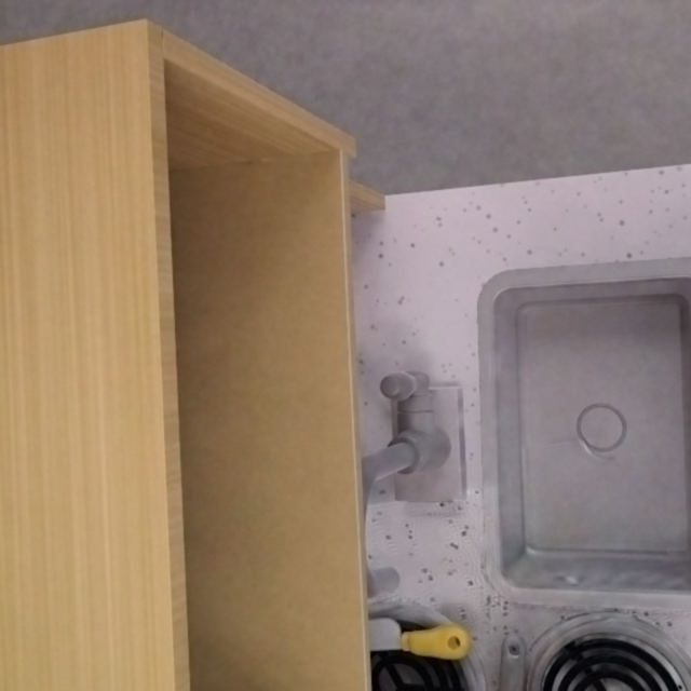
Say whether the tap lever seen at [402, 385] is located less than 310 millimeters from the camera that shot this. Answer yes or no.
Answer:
No
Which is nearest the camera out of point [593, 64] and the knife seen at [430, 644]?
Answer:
The knife seen at [430, 644]
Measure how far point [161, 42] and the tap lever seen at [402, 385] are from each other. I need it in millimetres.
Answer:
373 millimeters
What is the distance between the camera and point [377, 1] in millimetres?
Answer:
1447 millimeters
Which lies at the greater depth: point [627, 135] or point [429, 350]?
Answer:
Point [627, 135]
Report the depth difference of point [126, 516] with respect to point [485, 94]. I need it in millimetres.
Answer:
-1017 millimeters
